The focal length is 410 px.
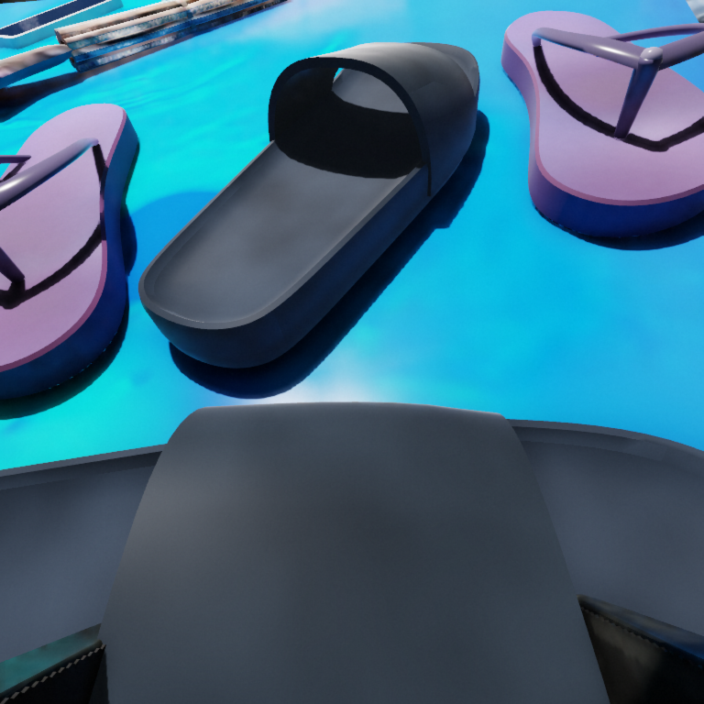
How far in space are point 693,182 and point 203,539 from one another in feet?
0.722

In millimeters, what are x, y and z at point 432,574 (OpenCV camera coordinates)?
(12, 34, 64)

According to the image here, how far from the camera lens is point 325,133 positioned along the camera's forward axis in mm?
239

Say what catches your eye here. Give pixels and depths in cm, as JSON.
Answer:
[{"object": "purple flip flop", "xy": [608, 160], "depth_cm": 18.9}, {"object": "hand broom", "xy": [152, 29], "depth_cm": 43.3}, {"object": "dark gray slide sandal", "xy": [245, 269], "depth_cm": 17.2}]

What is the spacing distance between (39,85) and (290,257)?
43.8cm

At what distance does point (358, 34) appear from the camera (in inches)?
15.71

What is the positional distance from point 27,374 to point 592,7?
50.9 cm

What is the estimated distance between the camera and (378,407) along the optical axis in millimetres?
94

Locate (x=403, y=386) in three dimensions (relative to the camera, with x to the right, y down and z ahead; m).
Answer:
(0.019, 0.012, 0.150)

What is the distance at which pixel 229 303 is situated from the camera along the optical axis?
15.8 centimetres

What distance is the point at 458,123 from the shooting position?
207 mm

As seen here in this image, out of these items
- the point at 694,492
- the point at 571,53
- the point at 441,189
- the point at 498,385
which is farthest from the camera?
the point at 571,53

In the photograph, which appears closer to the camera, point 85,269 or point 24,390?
point 24,390

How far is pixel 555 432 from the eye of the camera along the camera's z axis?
107 mm

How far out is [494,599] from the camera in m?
0.063

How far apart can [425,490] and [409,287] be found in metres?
0.120

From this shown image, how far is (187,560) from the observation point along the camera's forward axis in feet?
0.201

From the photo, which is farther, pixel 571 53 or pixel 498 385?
pixel 571 53
